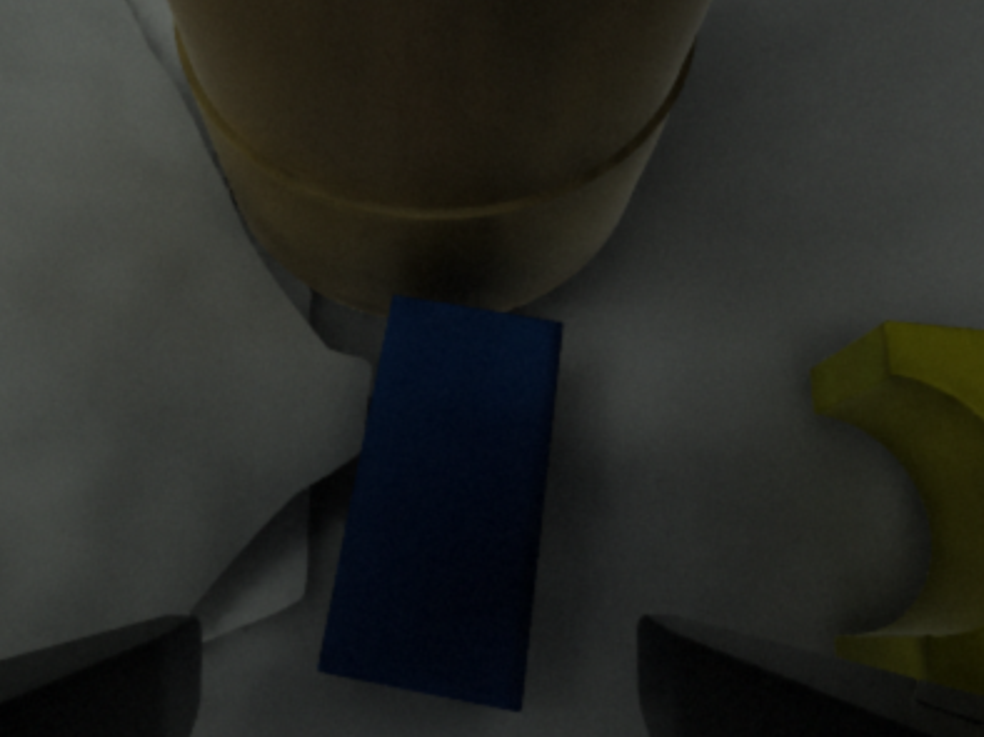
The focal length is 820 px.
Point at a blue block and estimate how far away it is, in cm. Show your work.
Pixel: (443, 570)
Edge pixels: (418, 691), (494, 312)
Size in pixels = √((494 - 418)² + (691 - 312)²) = 387 px
Actual size ≈ 5.9 cm
Distance from the camera = focal length × actual size / size in pixels = 820 × 5.9 / 387 = 12.5 cm
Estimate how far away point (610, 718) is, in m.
0.143
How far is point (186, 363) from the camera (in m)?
0.141
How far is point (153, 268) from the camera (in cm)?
15.0
